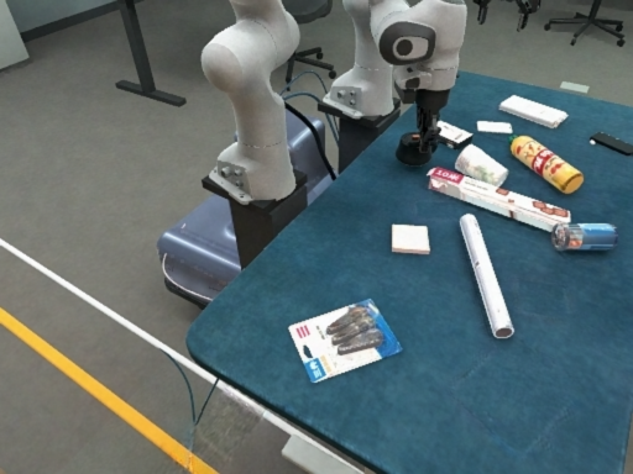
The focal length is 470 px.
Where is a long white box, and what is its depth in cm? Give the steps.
Pixel: (501, 203)
Opposite edges: (493, 211), (501, 189)
Apparent size = √((501 - 493)² + (211 - 189)²) = 23 px
Actual size ≈ 5.4 cm
Depth = focal length × actual size / apparent size = 470 × 5.4 / 23 = 110.3 cm
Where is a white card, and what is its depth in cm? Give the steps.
Pixel: (500, 128)
Opposite edges: (477, 126), (511, 128)
Apparent size = √((511 - 477)² + (128 - 126)²) = 34 px
Actual size ≈ 9.9 cm
Depth = focal length × actual size / apparent size = 470 × 9.9 / 34 = 136.9 cm
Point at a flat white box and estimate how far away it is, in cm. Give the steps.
Pixel: (526, 105)
Opposite edges: (503, 101), (562, 121)
Apparent size = √((562 - 503)² + (121 - 101)²) = 62 px
Actual size ≈ 18.2 cm
Depth = focal length × actual size / apparent size = 470 × 18.2 / 62 = 138.0 cm
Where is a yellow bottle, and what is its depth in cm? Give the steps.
Pixel: (550, 166)
Opposite edges: (513, 141), (578, 186)
Apparent size = √((578 - 513)² + (186 - 141)²) = 79 px
Actual size ≈ 20.5 cm
Depth = focal length × actual size / apparent size = 470 × 20.5 / 79 = 122.0 cm
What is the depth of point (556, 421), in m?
0.72
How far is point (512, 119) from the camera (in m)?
1.42
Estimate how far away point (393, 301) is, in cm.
90.0
